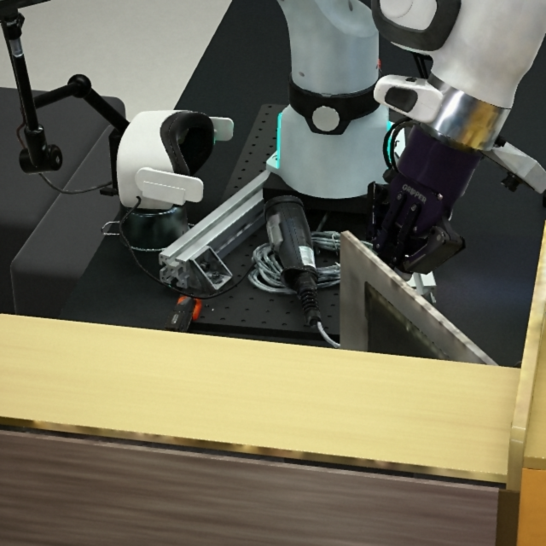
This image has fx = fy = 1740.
**Question:** Taking depth into account, what's the distance between the grey cable at (284, 289) and the white vr headset at (175, 136)? (in feet)
**Answer:** roughly 0.8 feet

**Question:** How much more depth does the spot at pixel (122, 213) have than the spot at pixel (372, 424)? (in feet)
**Answer:** roughly 2.6 feet

**Question:** If I'm looking through this camera, how far away is the grey cable at (284, 289)? (in feet)
**Answer:** roughly 7.0 feet

**Question:** Estimate the real-world distance between the spot at pixel (438, 134) and the spot at pixel (122, 213). (in feet)
**Answer:** roughly 2.2 feet

**Question:** Could you estimate how far the white vr headset at (175, 136) is from the camera? (in feet)
**Answer:** roughly 7.2 feet

